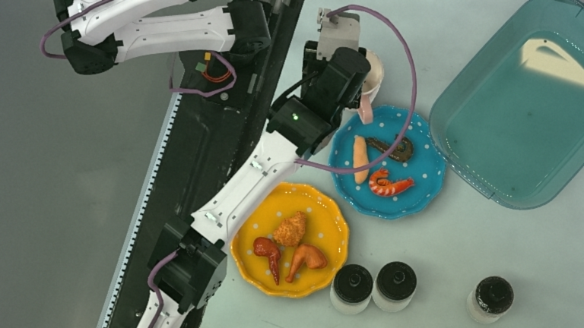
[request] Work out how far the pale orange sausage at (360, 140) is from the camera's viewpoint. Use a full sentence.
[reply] From the viewpoint of this photo, the pale orange sausage at (360, 140) is 2.03m away.
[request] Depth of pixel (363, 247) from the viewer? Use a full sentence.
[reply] Looking through the camera, pixel (363, 247) is about 2.00m away.
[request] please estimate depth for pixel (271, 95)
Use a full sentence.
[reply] Along the camera's viewing axis, pixel (271, 95) is 2.09m out.
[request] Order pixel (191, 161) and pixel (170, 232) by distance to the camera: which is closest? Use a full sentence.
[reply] In this photo, of pixel (191, 161) and pixel (170, 232), the one closer to the camera is pixel (170, 232).
